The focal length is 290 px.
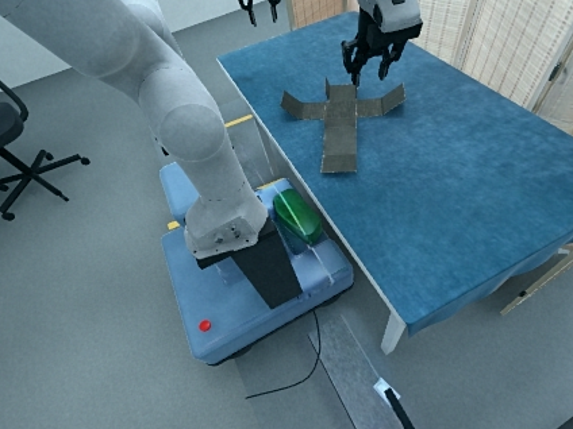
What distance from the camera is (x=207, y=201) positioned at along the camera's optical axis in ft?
2.18

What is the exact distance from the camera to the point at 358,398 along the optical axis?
105.8 cm

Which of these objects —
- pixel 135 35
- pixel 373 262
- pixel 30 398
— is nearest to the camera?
pixel 135 35

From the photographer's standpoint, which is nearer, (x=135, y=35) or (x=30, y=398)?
(x=135, y=35)

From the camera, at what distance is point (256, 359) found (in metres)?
1.25

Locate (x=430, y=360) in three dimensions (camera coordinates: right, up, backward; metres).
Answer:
(0.609, -0.612, -1.075)

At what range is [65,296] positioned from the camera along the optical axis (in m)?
1.70

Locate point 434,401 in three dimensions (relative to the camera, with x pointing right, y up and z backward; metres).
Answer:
(0.584, -0.729, -0.988)

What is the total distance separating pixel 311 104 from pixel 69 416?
5.387 feet

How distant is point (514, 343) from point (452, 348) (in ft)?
0.84

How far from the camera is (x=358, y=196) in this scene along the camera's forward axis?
2.528 feet

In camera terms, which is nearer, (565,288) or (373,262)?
(373,262)

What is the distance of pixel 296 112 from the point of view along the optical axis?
3.396 feet

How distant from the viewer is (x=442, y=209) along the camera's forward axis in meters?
0.69

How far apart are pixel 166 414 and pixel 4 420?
74.5 cm

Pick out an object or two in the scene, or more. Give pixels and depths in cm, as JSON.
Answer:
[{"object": "unfolded dark cardboard box", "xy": [339, 124], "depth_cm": 95.0}]

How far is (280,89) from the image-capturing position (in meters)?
1.18

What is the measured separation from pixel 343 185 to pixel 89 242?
1.76 meters
